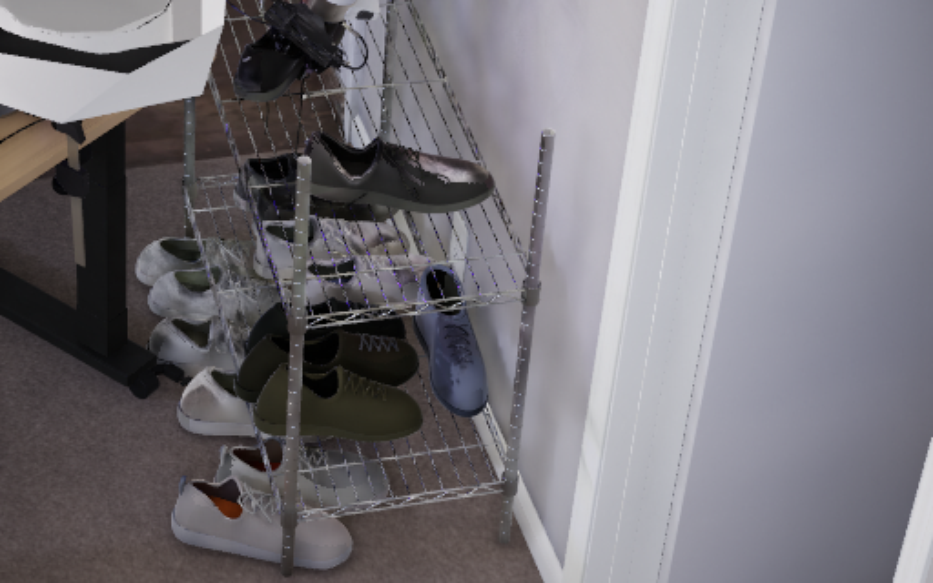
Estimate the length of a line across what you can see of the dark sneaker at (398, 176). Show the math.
True size ≈ 10.1 cm
Edges: (397, 207), (400, 146)
Size in the image = sqrt((400 - 397)^2 + (207 - 146)^2) = 61 px
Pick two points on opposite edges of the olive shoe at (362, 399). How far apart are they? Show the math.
True size ≈ 10.9 cm
Edges: (357, 440), (365, 377)
Size in the image = sqrt((365 - 357)^2 + (440 - 377)^2) = 64 px
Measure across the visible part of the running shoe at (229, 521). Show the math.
True size ≈ 13.1 cm
Edges: (223, 551), (238, 477)
Size in the image = sqrt((238 - 223)^2 + (551 - 477)^2) = 76 px
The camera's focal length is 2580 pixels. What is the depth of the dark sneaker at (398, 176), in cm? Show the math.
Distance = focal length * true size / size in the image = 2580 * 10.1 / 61 = 427.2 cm
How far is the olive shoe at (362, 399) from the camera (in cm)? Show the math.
Distance = focal length * true size / size in the image = 2580 * 10.9 / 64 = 439.4 cm
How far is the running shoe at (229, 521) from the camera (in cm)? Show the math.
Distance = focal length * true size / size in the image = 2580 * 13.1 / 76 = 444.7 cm
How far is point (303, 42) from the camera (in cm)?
423.0
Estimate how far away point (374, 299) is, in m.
4.655
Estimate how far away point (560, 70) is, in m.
4.006
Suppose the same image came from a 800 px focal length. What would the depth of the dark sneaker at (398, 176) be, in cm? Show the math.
Distance = focal length * true size / size in the image = 800 * 10.1 / 61 = 132.5 cm
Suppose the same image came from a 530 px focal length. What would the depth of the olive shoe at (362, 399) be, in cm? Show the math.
Distance = focal length * true size / size in the image = 530 * 10.9 / 64 = 90.3 cm
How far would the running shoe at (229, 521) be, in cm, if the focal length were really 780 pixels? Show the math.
Distance = focal length * true size / size in the image = 780 * 13.1 / 76 = 134.4 cm
